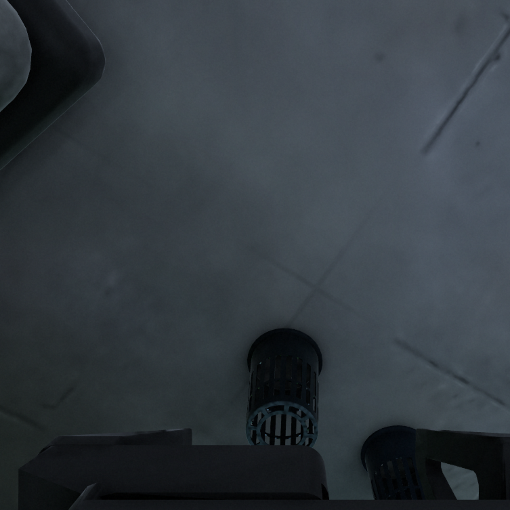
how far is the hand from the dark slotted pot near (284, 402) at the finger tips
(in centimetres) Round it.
22

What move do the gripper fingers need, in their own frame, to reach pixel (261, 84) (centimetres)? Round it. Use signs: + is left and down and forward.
(3, -21, 24)

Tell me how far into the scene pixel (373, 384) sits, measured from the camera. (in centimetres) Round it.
53

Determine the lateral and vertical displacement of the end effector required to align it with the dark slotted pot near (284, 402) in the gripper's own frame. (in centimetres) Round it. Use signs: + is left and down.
(1, 6)

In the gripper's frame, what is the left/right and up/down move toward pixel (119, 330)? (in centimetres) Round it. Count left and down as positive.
(19, 2)

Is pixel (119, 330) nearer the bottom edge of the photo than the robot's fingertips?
no

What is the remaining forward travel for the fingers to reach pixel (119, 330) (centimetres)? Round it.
31

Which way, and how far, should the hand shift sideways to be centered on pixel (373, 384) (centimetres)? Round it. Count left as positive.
-8

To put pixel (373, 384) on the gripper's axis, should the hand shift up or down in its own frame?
down

